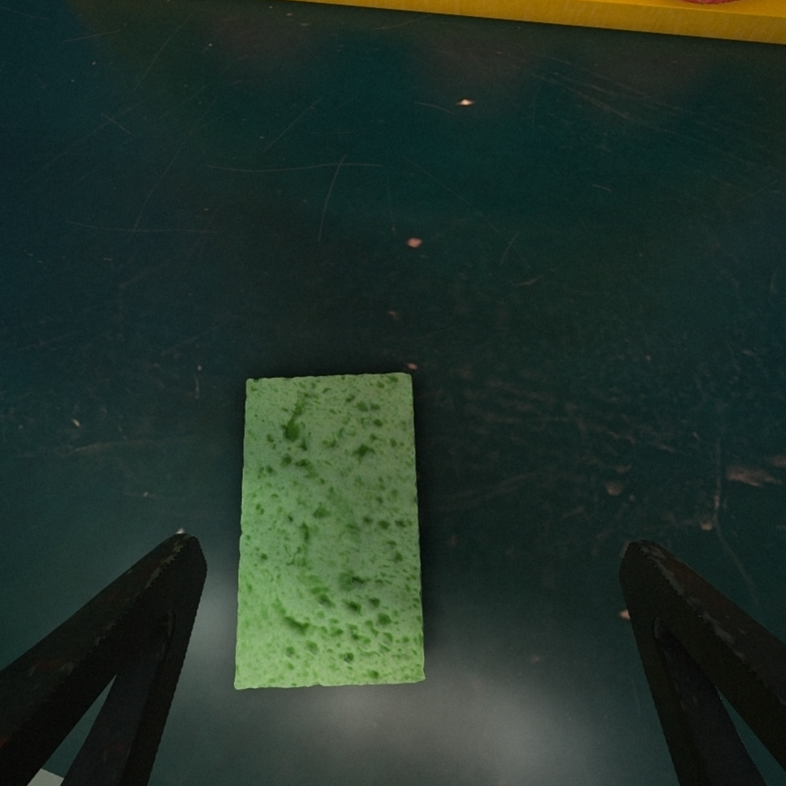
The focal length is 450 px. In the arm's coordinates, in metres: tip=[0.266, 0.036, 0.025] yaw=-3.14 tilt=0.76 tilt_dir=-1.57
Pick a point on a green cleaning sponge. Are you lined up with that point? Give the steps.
Green cleaning sponge: at (349, 618)
Where the gripper would land if it went straight down: (409, 512)
Gap right in the picture ≈ -0.022 m
Gap up in the picture ≈ -0.037 m
Picture right, in the arm's axes = (cos(yaw), sin(yaw)) = (cos(-3.14), sin(-3.14)) = (-1.000, -0.002)
Picture up, in the arm's axes = (-sin(yaw), cos(yaw)) = (0.002, -1.000)
Move = gap right * picture right + gap up * picture up = -0.022 * (-1.000, -0.002) + (-0.037) * (0.002, -1.000) = (0.022, 0.037) m
New position = tip + move = (0.266, 0.036) + (0.022, 0.037) = (0.288, 0.073) m
Length of the move = sqrt(0.022^2 + 0.037^2) = 0.043 m
Lined up (within 0.02 m)? 0.043 >= 0.02, so no
